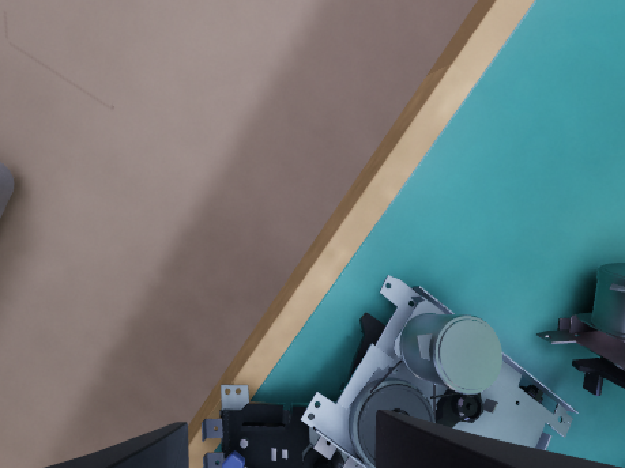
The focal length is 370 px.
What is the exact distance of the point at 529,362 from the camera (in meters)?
0.212

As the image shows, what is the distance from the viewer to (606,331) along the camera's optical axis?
0.183 m

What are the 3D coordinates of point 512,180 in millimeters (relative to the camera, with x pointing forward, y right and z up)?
(189, 95, 25)

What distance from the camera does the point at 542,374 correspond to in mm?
215

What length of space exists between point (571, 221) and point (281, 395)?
0.566 ft

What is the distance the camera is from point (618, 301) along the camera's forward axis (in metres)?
0.177

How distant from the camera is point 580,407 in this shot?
0.222 m

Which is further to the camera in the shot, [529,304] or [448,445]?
[529,304]

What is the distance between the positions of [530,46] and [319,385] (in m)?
0.191

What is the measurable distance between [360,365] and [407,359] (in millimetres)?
22

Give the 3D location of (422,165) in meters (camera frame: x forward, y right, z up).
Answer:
(0.182, 0.051, 0.032)

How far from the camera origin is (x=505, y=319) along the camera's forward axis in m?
0.205

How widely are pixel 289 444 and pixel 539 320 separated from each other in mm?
147

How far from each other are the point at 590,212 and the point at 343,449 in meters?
0.165

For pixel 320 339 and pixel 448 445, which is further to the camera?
pixel 320 339

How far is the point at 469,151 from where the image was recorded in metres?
0.184

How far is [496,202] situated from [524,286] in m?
0.049

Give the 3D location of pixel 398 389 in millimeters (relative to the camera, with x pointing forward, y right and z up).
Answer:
(171, 38, -71)

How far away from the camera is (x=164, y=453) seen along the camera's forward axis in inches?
2.56

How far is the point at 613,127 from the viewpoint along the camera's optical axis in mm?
190

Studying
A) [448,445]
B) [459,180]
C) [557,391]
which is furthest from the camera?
[557,391]

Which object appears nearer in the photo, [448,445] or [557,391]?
[448,445]

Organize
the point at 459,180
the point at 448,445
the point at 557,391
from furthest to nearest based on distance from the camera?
the point at 557,391
the point at 459,180
the point at 448,445
